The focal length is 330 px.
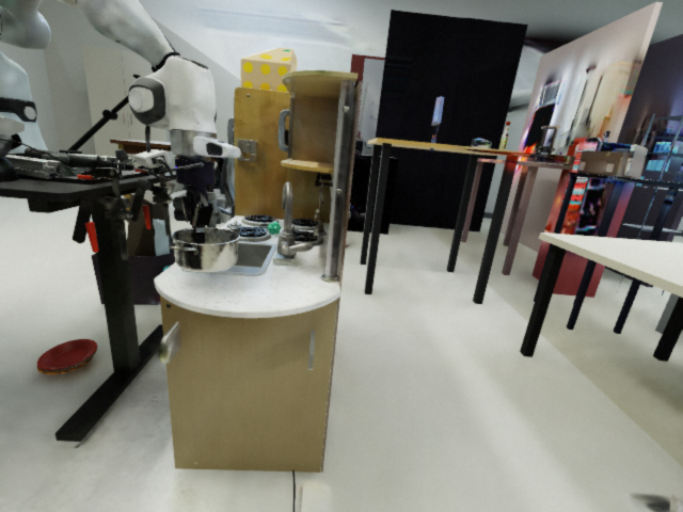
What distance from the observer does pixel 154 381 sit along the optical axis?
46.77 inches

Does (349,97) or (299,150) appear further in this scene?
(299,150)

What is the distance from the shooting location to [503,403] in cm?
124.4

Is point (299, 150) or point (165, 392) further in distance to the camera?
point (165, 392)

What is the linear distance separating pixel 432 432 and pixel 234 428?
635 mm

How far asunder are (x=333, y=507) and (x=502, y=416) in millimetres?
693

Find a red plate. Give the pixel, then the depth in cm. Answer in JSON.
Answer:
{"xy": [70, 356], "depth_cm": 123.3}

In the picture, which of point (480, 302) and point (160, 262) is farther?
point (480, 302)

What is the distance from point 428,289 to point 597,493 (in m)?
1.395

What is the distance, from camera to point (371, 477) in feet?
3.001

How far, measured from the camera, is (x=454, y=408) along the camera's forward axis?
119.9 centimetres

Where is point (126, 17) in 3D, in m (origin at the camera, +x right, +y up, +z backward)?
(-0.433, 0.480, -0.665)

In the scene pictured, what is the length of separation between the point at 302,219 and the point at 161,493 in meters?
0.907

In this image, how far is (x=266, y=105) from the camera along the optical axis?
1.178 metres

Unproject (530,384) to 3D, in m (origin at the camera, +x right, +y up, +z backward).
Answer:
(0.785, -0.533, -1.370)

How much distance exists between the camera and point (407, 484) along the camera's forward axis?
35.57 inches

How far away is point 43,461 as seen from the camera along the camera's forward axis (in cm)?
87.2

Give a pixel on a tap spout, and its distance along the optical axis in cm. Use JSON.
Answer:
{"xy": [286, 205], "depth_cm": 81.0}

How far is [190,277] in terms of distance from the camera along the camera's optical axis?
69.7 cm

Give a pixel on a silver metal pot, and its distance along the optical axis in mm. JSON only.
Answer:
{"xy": [219, 250], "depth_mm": 630}
